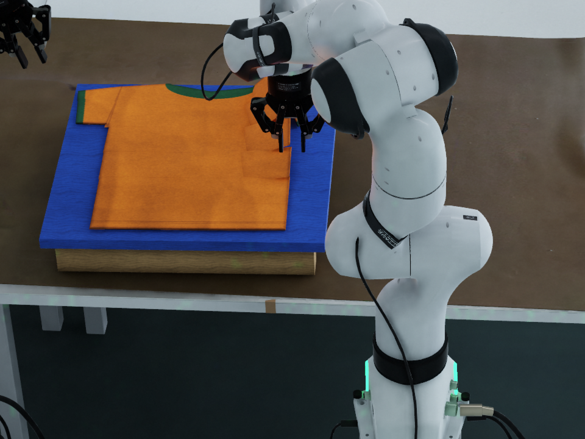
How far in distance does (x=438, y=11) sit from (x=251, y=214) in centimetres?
81.9

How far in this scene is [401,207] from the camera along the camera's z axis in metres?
3.316

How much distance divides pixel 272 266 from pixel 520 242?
427mm

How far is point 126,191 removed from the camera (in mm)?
3856

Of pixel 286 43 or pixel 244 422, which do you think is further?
pixel 244 422

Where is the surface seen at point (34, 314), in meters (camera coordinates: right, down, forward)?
(-0.558, 0.206, 4.907)

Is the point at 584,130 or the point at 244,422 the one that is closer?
the point at 584,130

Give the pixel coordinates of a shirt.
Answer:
[164, 155]

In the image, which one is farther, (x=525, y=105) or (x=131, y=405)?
(x=131, y=405)

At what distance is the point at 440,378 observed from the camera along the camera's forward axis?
3.589m

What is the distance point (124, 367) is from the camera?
4.764 metres

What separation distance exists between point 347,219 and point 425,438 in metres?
0.385

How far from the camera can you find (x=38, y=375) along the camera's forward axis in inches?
187.18

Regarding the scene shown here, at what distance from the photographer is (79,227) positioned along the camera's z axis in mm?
3793

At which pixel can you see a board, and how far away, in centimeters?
(301,250), 374.8 centimeters

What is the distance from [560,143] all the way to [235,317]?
1.067 metres

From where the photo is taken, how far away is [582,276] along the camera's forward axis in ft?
12.393

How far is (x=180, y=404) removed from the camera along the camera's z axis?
4.667 meters

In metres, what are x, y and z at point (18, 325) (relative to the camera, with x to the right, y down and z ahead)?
(-0.590, 0.228, 4.882)
